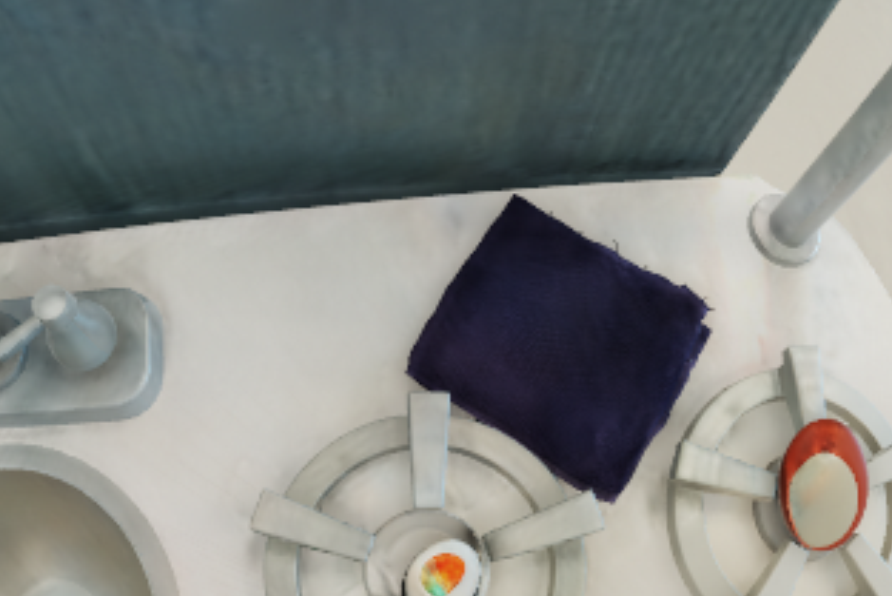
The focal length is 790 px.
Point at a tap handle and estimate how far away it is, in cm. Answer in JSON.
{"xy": [69, 326], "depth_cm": 29.4}
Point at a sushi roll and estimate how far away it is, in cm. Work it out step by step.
Position in the image: (454, 580)
Edge pixels: (402, 583), (481, 583)
Apparent size = 481 - 402 = 79 px
Physical size ~ 2.8 cm
Distance from the camera = focal length * physical size / apparent size = 790 * 2.8 / 79 = 28.0 cm
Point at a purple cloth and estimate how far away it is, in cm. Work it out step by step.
Position in the image: (602, 369)
Edge pixels: (454, 276), (669, 411)
Apparent size = sqrt((669 - 454)**2 + (411 - 276)**2) = 254 px
Physical size ~ 11.3 cm
Distance from the camera = focal length * physical size / apparent size = 790 * 11.3 / 254 = 35.1 cm
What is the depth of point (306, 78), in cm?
29.6
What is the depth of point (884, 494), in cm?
31.8
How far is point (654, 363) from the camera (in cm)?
33.8
